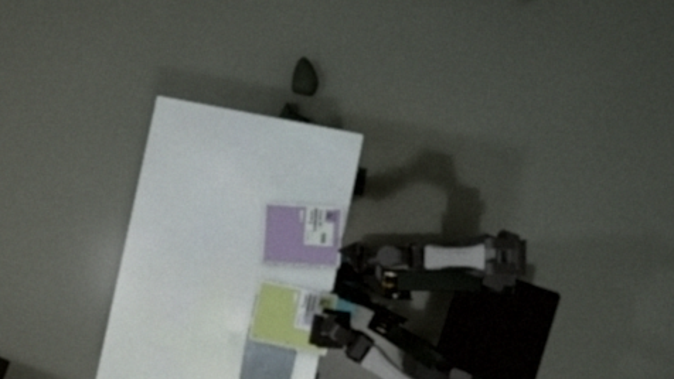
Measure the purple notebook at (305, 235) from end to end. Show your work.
True size ≈ 25.9 cm
Endpoints: (263, 233), (340, 238)
Apparent size = √((340 - 263)² + (238 - 233)²) = 77 px
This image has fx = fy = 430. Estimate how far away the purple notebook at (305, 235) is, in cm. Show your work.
Distance = focal length × true size / apparent size = 430 × 25.9 / 77 = 144.6 cm
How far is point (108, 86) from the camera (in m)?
2.257
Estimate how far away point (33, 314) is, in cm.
222.8
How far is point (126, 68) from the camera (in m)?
2.257
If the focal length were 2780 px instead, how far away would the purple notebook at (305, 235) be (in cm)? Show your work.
Distance = focal length × true size / apparent size = 2780 × 25.9 / 77 = 935.1 cm
